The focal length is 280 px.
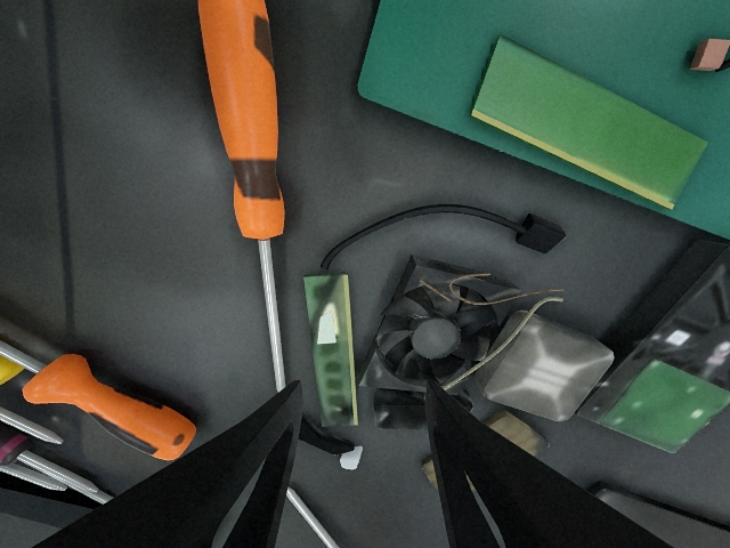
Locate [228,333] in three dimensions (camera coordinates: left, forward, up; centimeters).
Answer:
(10.2, 21.1, -4.5)

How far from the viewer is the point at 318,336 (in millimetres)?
207

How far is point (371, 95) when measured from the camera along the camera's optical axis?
152mm

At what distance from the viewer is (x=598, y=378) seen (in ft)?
0.67

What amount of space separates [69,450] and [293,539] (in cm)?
22.6

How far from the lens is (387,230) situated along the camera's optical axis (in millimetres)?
186

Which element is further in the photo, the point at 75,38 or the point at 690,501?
the point at 690,501

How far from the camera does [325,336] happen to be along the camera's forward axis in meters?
0.21

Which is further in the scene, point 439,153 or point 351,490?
point 351,490

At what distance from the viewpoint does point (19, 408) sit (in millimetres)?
232

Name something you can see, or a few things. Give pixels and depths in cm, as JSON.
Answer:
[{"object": "silver heatsink", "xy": [522, 376], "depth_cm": 20.3}, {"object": "green ram stick", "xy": [324, 320], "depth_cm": 20.3}, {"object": "orange screwdriver", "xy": [228, 64], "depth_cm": 12.9}, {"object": "black cooling fan", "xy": [424, 323], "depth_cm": 18.9}]

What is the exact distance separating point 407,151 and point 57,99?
0.20m

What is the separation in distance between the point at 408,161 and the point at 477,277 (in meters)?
0.08

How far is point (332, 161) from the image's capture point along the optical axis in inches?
6.76

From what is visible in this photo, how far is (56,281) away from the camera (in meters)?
0.20

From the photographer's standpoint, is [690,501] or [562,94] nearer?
[562,94]

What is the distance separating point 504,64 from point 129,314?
11.18 inches

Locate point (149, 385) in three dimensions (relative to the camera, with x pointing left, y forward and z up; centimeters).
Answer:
(17.2, 22.6, -8.9)
